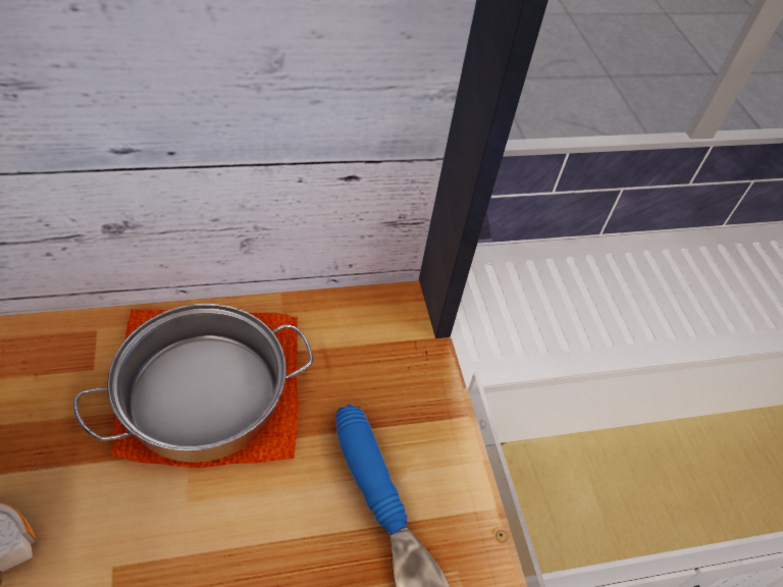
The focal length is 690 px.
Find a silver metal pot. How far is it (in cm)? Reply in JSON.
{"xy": [193, 380], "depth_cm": 44.7}
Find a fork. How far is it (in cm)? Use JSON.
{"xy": [372, 471], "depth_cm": 40.8}
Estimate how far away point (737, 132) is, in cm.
52.5
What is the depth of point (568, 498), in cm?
53.7
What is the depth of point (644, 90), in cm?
173.6
